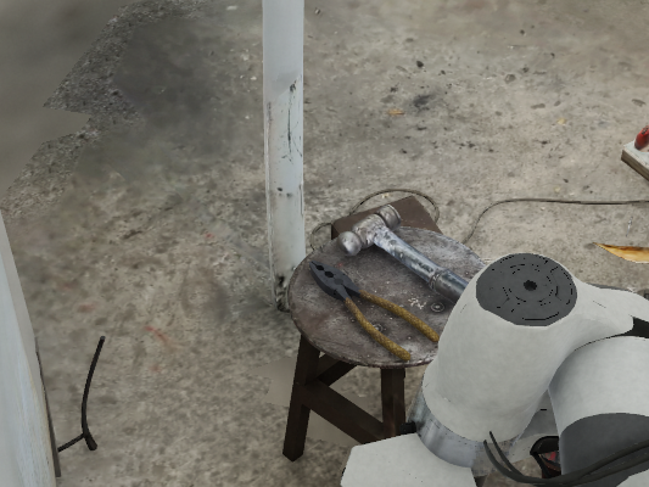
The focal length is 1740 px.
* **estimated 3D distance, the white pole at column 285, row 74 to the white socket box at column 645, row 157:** 0.7 m
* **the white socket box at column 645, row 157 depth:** 2.5 m
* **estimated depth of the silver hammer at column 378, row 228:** 2.0 m
